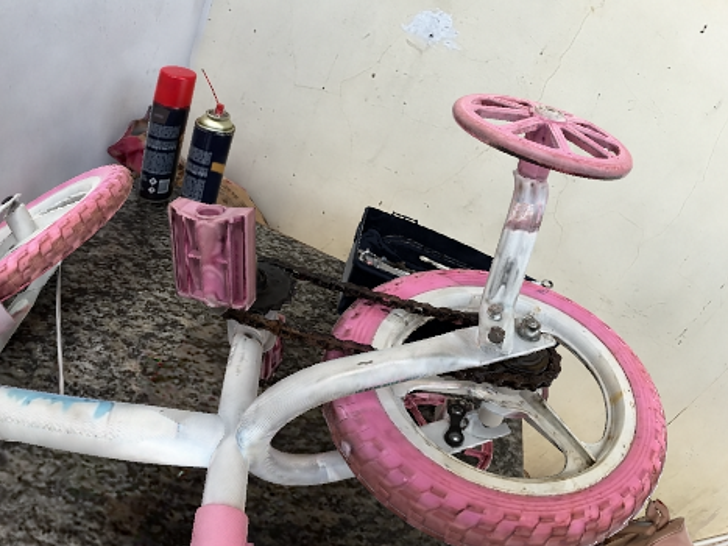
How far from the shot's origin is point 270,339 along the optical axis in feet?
1.192

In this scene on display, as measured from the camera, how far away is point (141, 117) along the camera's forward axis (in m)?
0.757

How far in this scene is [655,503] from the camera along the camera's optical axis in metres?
0.731

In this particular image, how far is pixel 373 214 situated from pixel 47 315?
17.97 inches

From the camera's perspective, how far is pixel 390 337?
349 millimetres

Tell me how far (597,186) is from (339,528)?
0.724m

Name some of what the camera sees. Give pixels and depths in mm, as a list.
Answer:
- black spray can (156, 194): 617 mm

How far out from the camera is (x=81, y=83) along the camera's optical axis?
54.9cm

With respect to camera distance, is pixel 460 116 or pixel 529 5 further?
pixel 529 5

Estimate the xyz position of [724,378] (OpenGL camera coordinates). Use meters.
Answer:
(0.915, -0.250, -0.910)

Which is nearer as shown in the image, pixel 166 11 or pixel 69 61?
pixel 69 61

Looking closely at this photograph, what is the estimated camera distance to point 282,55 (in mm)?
785

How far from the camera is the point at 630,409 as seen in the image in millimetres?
302

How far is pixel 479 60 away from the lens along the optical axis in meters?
0.721

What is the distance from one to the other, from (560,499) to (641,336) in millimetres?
848

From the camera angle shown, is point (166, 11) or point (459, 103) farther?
point (166, 11)

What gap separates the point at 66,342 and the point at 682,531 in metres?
1.075

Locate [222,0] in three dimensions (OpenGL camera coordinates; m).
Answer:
(-0.258, 0.517, -0.745)
